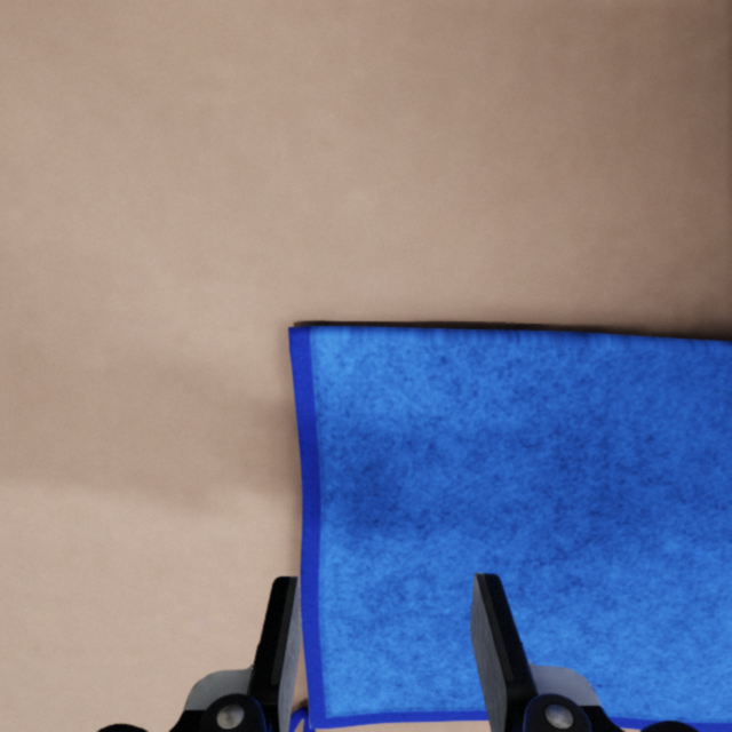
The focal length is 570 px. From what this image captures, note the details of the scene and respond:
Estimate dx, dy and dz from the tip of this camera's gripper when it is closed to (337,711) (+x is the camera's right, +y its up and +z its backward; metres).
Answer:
(-0.015, -0.061, -0.048)

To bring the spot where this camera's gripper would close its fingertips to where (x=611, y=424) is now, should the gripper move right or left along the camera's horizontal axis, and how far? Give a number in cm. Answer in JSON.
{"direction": "right", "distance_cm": 6.6}

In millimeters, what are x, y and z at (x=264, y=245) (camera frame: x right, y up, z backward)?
(-28, 34, -159)

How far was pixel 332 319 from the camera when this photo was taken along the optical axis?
165 millimetres

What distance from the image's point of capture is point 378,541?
0.596 ft

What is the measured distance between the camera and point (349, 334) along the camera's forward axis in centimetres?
15.9

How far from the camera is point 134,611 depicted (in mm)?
201

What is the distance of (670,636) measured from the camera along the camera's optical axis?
188 mm

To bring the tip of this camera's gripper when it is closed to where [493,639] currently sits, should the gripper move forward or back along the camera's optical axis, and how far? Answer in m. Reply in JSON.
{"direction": "back", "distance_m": 0.028}

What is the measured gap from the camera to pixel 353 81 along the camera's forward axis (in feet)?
0.48

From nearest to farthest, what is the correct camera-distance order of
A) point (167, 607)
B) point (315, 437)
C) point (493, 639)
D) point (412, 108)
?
point (493, 639)
point (412, 108)
point (315, 437)
point (167, 607)

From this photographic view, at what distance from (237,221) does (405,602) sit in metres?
0.13

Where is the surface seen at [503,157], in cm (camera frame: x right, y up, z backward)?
(3.6, 5.5, -15.0)

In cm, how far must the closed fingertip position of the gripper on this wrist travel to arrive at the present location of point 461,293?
8.6

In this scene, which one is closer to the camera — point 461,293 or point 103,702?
point 461,293

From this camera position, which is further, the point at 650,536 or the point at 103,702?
the point at 103,702

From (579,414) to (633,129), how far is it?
7.7 centimetres

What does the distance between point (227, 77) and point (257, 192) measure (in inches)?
1.14

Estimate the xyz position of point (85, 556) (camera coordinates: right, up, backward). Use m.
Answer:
(-0.096, -0.065, -0.195)

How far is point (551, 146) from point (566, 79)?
0.02 m

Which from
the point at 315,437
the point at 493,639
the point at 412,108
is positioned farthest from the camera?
the point at 315,437

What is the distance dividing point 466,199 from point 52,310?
0.12m

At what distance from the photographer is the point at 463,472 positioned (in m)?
0.17

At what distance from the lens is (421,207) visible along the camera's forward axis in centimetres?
15.4

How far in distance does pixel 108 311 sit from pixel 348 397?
0.07m

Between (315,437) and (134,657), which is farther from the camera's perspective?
(134,657)

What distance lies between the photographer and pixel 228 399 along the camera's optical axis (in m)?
0.17
